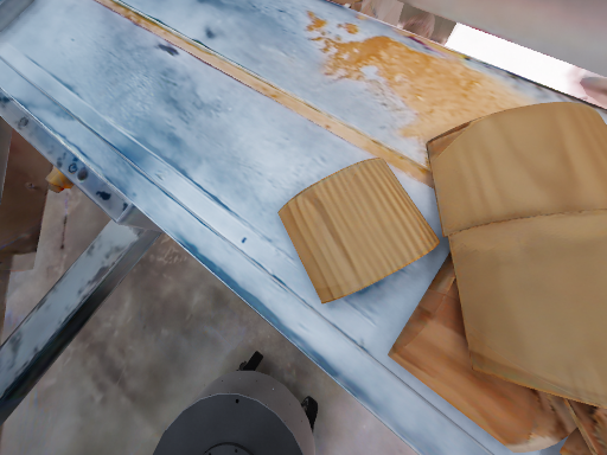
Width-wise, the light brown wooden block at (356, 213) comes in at 12 cm.
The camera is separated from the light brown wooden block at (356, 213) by 16 cm.
